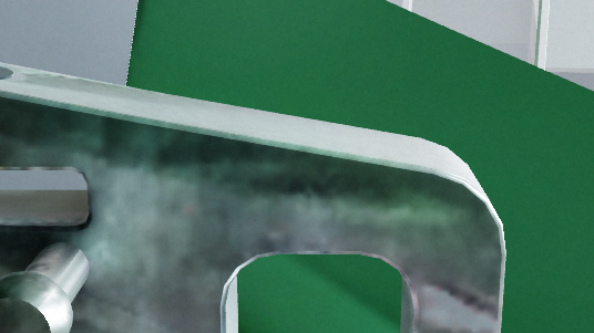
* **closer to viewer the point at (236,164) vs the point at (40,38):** point at (236,164)
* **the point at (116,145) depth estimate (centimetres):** 13
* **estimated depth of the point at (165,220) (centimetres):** 13
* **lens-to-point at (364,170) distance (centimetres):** 13
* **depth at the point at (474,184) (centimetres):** 14
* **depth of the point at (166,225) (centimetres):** 13
